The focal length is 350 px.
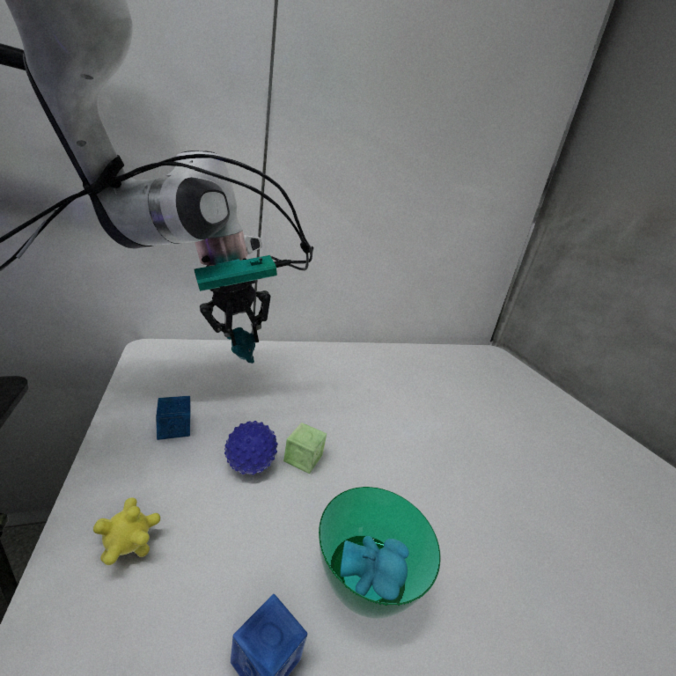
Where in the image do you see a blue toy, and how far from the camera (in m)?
(374,571), 0.445 m

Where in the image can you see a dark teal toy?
(241, 348)

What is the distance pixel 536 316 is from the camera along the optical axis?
1171mm

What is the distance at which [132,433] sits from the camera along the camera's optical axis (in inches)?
24.41

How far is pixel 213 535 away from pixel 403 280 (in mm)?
834

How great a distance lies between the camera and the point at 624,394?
917mm

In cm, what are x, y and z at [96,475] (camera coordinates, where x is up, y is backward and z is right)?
(-21.1, -53.2, -37.0)

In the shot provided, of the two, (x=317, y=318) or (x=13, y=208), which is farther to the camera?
(x=317, y=318)

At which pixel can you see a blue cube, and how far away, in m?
(263,651), 0.336 m

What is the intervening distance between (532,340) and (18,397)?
4.322 feet

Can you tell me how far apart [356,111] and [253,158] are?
0.271 m

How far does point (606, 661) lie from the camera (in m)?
0.426

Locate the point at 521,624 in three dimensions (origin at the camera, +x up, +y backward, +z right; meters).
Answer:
(-0.368, -0.447, 0.236)

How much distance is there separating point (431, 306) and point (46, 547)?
41.36 inches

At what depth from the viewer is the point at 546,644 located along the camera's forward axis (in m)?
0.431

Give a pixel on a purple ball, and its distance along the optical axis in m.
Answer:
(251,439), 0.549 m

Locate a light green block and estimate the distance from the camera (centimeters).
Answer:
[306, 456], 59.7 centimeters

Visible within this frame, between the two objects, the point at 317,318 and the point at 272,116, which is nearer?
the point at 272,116

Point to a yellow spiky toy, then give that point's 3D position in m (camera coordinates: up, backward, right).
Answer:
[115,540], at (-0.238, -0.410, -0.262)

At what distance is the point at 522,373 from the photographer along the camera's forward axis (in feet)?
3.714

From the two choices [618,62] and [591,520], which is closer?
[591,520]

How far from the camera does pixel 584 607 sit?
0.480 m

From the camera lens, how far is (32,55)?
37.1 centimetres
